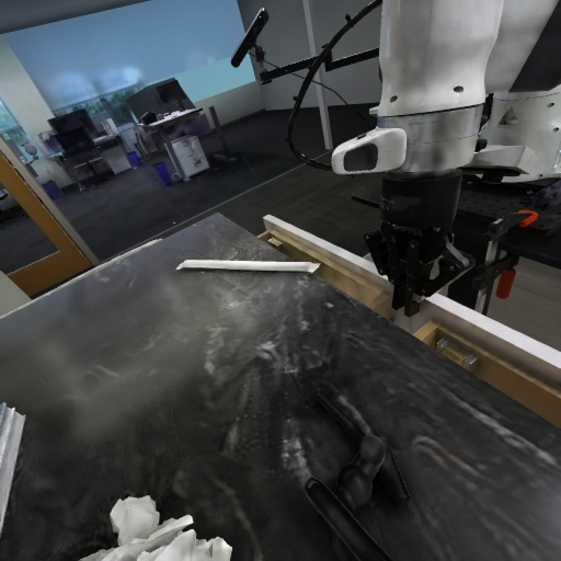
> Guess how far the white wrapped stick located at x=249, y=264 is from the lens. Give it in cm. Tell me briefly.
It's about 41.3 cm away.
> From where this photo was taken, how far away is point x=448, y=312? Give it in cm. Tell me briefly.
Estimated at 33.8 cm.
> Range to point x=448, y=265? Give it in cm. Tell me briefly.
Point x=448, y=265 sits about 28.7 cm away.
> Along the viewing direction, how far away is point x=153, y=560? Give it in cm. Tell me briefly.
Maybe 14.9 cm.
